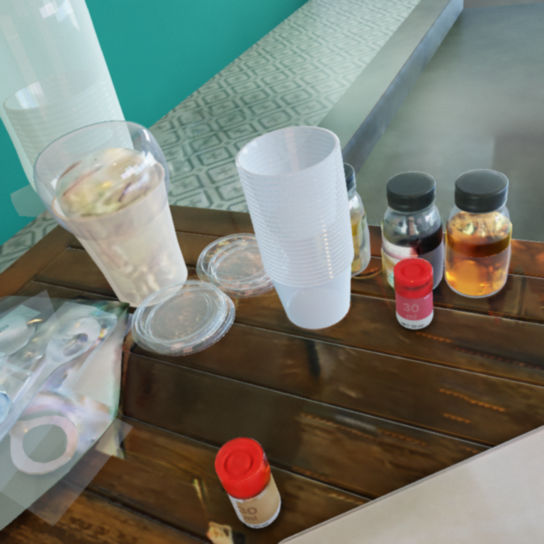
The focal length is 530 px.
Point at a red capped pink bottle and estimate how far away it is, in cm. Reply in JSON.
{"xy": [419, 312], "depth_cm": 36.5}
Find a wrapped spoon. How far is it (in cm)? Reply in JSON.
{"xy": [78, 437], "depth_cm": 33.9}
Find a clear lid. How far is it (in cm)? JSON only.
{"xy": [227, 261], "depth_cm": 44.8}
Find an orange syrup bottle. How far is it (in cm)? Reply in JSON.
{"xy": [487, 246], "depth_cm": 35.6}
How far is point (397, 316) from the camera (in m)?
0.381
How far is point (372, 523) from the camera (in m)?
0.264
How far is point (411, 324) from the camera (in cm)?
37.3
